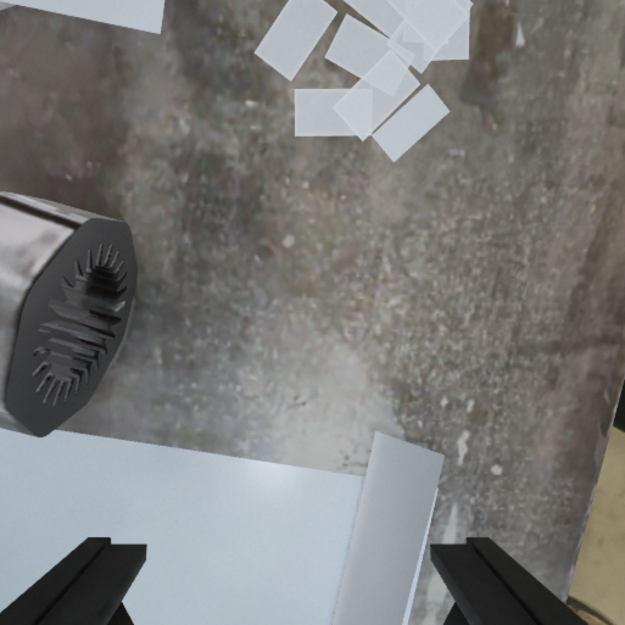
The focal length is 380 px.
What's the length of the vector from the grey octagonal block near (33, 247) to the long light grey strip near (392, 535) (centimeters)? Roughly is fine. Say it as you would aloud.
Twenty-five centimetres.
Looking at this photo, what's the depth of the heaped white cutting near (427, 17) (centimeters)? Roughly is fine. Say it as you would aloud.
Nineteen centimetres.
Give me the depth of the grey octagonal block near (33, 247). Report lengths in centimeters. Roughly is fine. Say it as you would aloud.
Thirteen centimetres.
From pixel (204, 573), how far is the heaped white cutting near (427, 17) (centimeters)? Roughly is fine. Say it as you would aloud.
Thirty-five centimetres.
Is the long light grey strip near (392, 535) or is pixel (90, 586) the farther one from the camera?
The long light grey strip near (392, 535).
